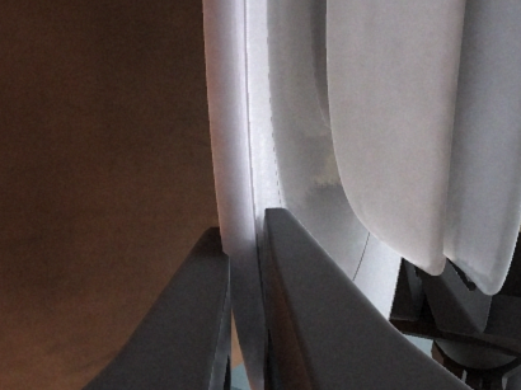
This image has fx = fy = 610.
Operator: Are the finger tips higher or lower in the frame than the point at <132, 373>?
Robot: Higher.
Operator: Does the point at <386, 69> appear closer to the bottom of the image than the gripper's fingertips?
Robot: No.
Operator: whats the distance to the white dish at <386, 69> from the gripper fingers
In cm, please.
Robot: 4.6 cm.
